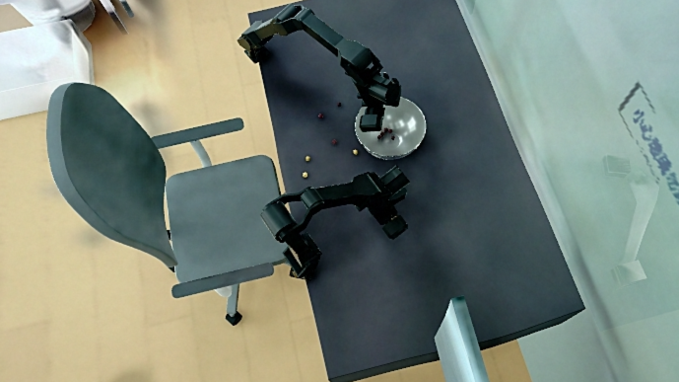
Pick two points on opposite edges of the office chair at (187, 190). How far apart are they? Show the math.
True span ~ 86.2 cm
Edge pixels: (63, 83), (274, 265)
Span in pixels = sqrt((274 - 63)**2 + (265 - 83)**2) = 279 px
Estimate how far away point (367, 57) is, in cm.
137.0
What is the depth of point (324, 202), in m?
1.184
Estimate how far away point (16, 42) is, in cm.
252.2
